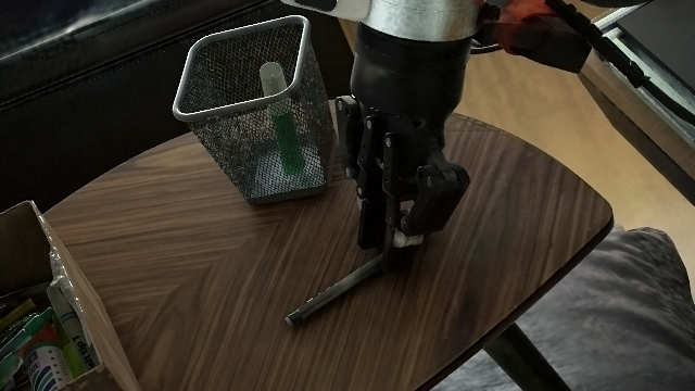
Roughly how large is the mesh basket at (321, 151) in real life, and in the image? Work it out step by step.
True size ~ 13.5 cm
Edges: (232, 29), (273, 201)
Size in the image = sqrt((273 - 232)**2 + (201 - 29)**2) = 177 px
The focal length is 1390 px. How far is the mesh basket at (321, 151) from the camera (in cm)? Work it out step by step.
Distance = focal length * true size / size in the image = 1390 * 13.5 / 177 = 106.0 cm
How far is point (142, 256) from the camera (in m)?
1.072
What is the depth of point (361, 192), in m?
0.965
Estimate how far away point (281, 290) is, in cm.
99.4
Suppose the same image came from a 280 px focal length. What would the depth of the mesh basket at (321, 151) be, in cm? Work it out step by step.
Distance = focal length * true size / size in the image = 280 * 13.5 / 177 = 21.4 cm
